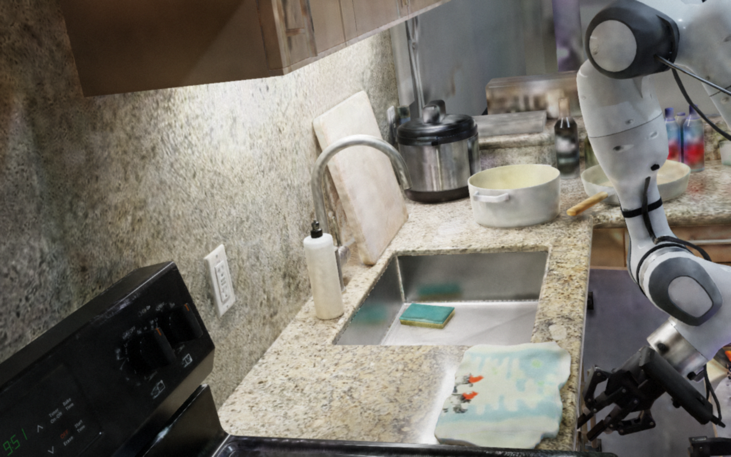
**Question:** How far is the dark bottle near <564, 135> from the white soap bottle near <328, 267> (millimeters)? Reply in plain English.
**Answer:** Straight line: 1050 millimetres.

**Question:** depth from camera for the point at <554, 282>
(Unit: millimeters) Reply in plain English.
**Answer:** Close to 1720 millimetres.

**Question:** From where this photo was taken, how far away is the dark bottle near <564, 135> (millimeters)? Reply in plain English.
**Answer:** 2390 millimetres from the camera.

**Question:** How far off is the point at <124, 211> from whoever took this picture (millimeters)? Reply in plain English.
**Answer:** Close to 1165 millimetres.

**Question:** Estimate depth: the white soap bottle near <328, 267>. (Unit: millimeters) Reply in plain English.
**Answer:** Maybe 1665 millimetres.

